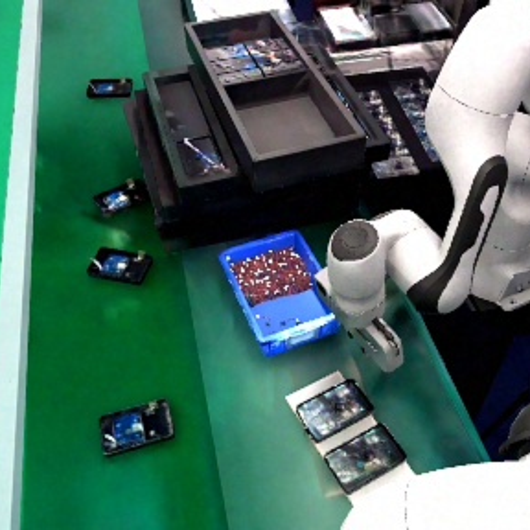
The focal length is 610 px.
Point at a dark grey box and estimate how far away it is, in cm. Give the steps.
Pixel: (271, 111)
Endpoints: (220, 120), (320, 73)
Apparent size = √((320 - 220)² + (120 - 73)²) = 110 px
Actual size ≈ 23.3 cm
Distance from the camera = focal length · actual size / apparent size = 610 · 23.3 / 110 = 129.2 cm
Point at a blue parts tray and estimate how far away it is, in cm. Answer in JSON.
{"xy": [282, 339], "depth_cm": 112.5}
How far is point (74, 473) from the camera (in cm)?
102.6
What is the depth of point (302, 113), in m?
1.307
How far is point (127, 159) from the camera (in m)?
1.572
